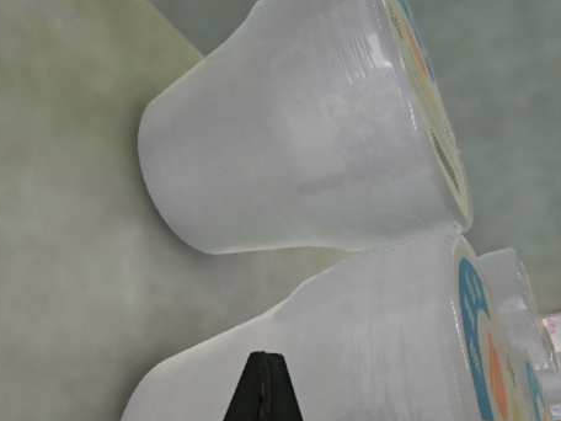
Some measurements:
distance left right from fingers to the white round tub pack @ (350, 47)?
From here, 29 mm right.
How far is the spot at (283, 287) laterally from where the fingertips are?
Roughly 8 mm right.
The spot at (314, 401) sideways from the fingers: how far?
About 13 mm right.
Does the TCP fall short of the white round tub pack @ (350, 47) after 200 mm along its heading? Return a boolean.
false
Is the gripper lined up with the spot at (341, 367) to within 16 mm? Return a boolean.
false
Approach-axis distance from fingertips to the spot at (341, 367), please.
The spot at (341, 367) is 17 mm ahead.
